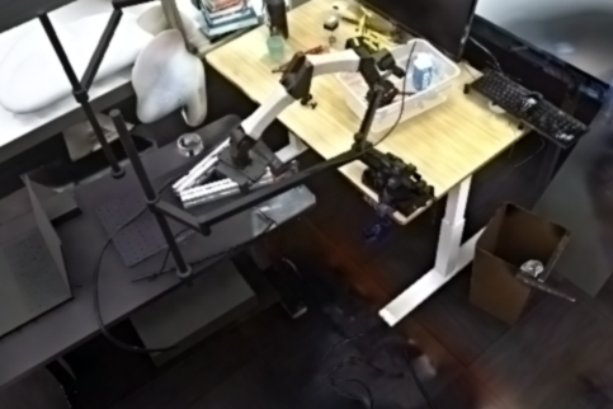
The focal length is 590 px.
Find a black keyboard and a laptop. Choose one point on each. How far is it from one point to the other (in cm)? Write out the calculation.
Black keyboard: at (548, 118), depth ≈ 205.8 cm
Laptop: at (32, 278), depth ≈ 187.8 cm
Offset in the image plane ≈ 180.7 cm
Depth offset = 205.8 − 187.8 = 18.0 cm
Distance = √(offset in the image plane² + depth offset²) = √(180.7² + 18.0²) = 181.6 cm
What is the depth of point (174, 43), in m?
2.455
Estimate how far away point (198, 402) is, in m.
2.377
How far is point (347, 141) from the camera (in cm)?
214.0
